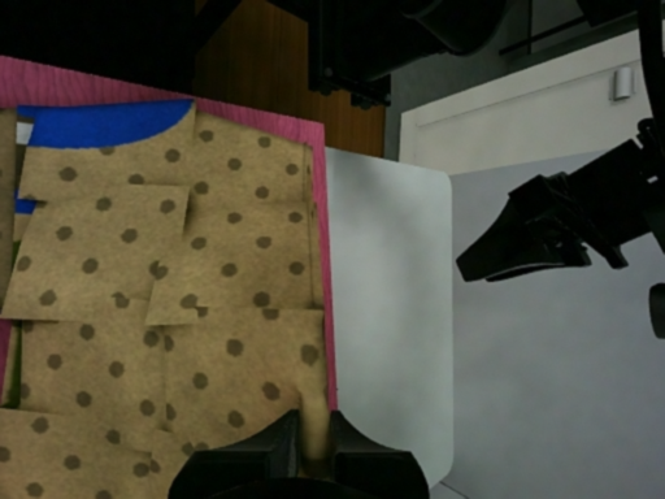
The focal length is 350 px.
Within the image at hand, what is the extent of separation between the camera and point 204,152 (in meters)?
0.220

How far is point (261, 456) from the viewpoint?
3.32 inches

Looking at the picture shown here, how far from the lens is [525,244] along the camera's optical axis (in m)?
0.251

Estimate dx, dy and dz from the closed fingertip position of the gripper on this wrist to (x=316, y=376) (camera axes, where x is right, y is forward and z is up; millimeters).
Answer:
(1, 4, 23)

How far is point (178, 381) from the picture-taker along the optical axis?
0.178m

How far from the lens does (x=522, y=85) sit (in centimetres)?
131.9

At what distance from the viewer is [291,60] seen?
1.334 metres

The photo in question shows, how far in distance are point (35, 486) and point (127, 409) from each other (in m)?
0.067

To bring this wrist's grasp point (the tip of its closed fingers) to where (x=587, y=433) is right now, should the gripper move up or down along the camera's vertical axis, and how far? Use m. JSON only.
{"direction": "down", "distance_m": 0.235}

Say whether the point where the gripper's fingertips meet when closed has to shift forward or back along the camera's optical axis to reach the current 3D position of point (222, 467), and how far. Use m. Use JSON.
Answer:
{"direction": "back", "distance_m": 0.070}

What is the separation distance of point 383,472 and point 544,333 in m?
0.767

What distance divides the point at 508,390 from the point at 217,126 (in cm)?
74.8

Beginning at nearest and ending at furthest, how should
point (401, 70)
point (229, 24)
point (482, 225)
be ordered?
point (482, 225) < point (229, 24) < point (401, 70)

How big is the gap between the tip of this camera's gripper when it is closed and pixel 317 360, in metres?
0.030

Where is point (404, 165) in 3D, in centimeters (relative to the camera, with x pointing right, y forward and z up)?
(12.3, 60.0, 14.2)

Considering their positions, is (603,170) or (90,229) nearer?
(90,229)

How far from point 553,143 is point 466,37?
1.107 metres

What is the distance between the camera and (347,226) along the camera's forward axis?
513 mm

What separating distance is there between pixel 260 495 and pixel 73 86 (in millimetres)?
263

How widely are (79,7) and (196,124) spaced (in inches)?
27.69

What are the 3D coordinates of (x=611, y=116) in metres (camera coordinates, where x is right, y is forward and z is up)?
(0.876, 1.110, 0.419)

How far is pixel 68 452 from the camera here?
186mm

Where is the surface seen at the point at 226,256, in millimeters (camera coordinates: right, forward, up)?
(-58, 195, -4)

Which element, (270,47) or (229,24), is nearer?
(229,24)

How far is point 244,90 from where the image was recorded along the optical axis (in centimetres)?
120.9

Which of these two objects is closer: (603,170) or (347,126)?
(603,170)

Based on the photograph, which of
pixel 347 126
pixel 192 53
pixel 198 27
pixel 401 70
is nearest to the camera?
pixel 198 27
